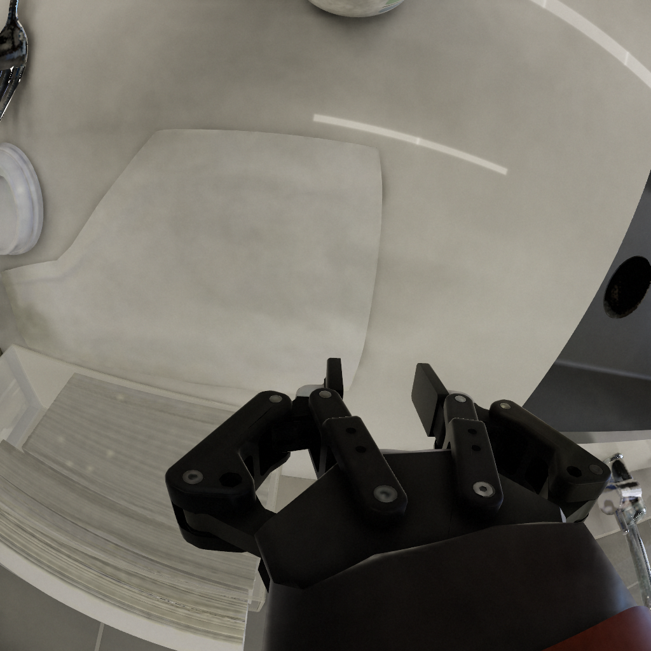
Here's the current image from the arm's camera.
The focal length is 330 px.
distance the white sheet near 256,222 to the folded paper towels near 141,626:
10.1 inches
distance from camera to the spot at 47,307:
8.3 inches
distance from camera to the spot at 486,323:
8.4 inches
